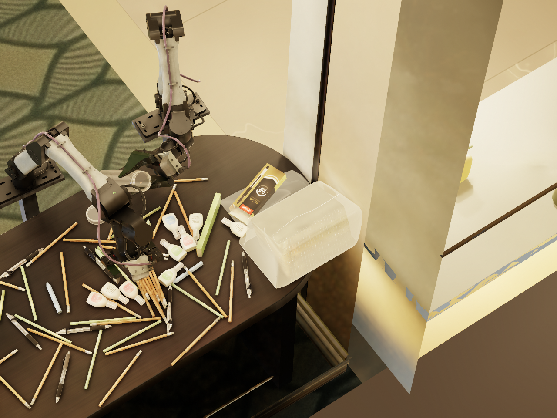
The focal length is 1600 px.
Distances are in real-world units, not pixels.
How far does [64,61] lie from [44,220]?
1.340 metres

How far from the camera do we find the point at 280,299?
4.254 m

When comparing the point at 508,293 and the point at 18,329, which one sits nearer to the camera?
the point at 18,329

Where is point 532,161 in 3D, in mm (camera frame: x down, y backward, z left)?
(-141, -4787, -762)

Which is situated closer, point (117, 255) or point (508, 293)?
point (117, 255)

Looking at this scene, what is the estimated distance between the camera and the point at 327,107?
4089 mm

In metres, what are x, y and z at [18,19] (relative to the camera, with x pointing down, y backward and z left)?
(-0.673, -5.680, 0.924)

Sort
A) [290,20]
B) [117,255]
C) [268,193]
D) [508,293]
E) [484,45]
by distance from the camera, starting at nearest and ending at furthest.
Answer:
[484,45], [117,255], [268,193], [508,293], [290,20]

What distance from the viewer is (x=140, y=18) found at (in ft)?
18.697

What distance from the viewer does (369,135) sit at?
12.972 ft

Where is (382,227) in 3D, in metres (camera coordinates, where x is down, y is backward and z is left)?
(0.051, -4.481, -0.292)

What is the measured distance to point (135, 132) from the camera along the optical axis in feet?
17.849

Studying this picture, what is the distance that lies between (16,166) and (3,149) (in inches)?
44.28

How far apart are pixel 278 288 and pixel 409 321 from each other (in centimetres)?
55.5

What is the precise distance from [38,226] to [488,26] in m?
1.508

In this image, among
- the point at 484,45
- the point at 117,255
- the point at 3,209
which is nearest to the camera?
the point at 484,45

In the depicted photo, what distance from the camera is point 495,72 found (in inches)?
221.40

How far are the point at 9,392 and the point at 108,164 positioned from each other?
1.424 metres

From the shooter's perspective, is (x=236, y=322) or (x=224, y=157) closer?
(x=236, y=322)

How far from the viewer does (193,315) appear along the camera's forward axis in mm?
4221

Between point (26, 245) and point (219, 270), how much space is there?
52.9 cm

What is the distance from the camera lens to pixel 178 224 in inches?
172.12

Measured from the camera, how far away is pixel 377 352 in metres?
5.019
